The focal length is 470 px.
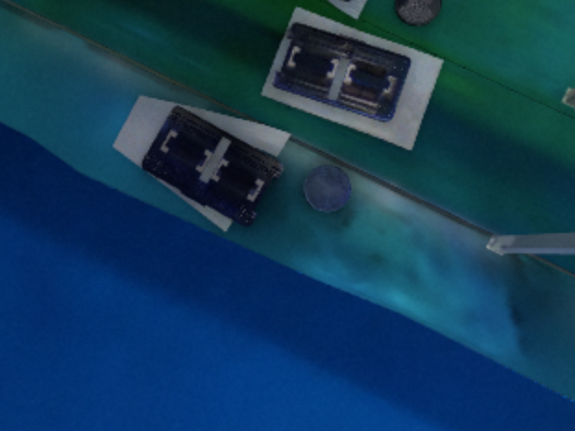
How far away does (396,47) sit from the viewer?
114.1 centimetres

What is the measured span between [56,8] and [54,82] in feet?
0.578

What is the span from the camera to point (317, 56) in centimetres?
110.7

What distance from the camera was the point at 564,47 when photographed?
1.201 meters

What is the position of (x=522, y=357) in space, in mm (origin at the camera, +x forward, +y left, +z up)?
(1137, -492, -313)

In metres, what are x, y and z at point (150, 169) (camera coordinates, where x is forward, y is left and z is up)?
(1.026, 0.314, 0.105)

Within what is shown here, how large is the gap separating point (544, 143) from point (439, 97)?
0.814ft

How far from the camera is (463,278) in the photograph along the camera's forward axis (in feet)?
3.706

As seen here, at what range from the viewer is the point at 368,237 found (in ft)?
3.620

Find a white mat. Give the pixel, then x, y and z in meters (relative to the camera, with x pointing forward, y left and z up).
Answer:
(145, 108), at (1.039, 0.329, 0.246)

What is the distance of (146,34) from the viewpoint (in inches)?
41.69

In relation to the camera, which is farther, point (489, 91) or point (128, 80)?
point (489, 91)

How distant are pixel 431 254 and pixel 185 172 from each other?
575 millimetres

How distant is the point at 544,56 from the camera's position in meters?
1.192

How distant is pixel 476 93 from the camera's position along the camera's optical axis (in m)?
1.167

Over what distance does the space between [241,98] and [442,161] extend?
47.0cm

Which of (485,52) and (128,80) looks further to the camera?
(485,52)

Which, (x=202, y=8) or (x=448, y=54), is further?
(x=448, y=54)
